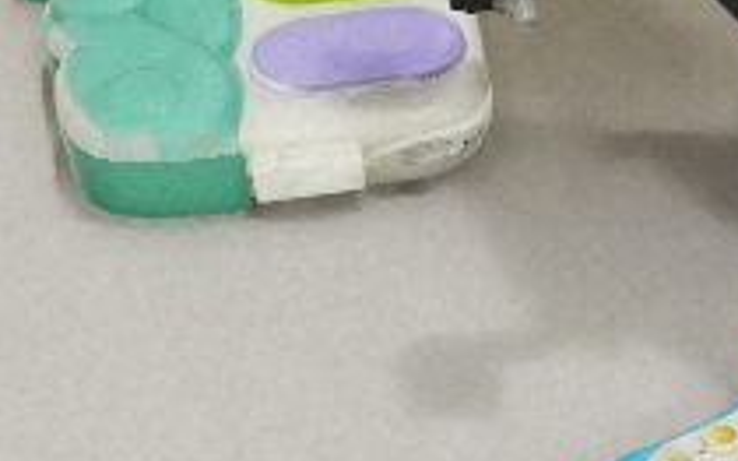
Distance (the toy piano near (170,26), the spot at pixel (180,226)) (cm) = 8.4
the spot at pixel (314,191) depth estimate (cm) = 82.5
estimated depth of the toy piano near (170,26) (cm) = 87.5
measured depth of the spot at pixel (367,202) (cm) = 83.4
